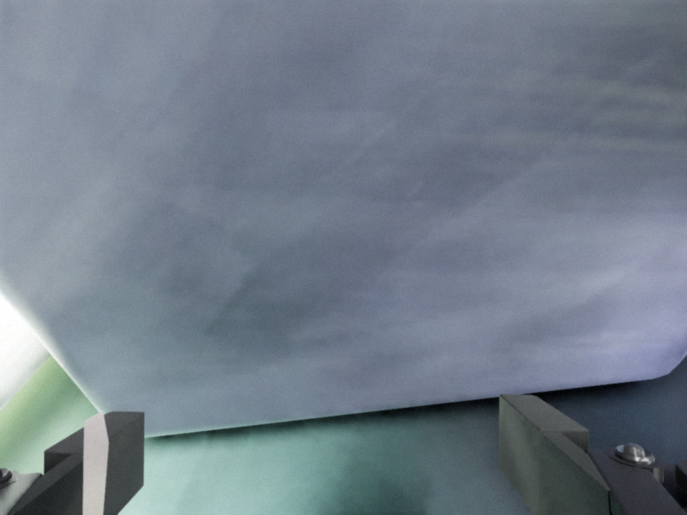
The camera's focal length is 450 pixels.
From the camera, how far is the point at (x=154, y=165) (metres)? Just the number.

0.07

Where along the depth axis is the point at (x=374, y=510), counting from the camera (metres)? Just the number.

0.11

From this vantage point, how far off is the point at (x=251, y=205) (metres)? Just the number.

0.08

